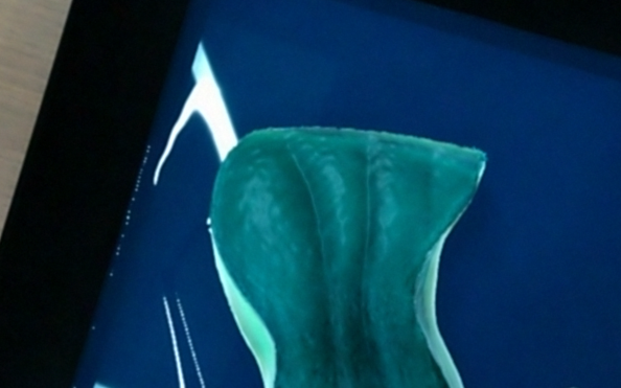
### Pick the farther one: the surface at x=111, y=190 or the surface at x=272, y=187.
the surface at x=111, y=190

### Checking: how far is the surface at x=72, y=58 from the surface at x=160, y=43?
~0.030 m

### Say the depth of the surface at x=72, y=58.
~0.114 m

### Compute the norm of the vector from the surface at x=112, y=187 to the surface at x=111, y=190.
~0.001 m

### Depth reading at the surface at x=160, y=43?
~0.138 m

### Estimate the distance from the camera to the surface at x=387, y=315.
~0.098 m

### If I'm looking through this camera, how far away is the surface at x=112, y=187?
~0.133 m

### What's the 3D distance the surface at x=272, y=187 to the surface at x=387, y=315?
~0.043 m

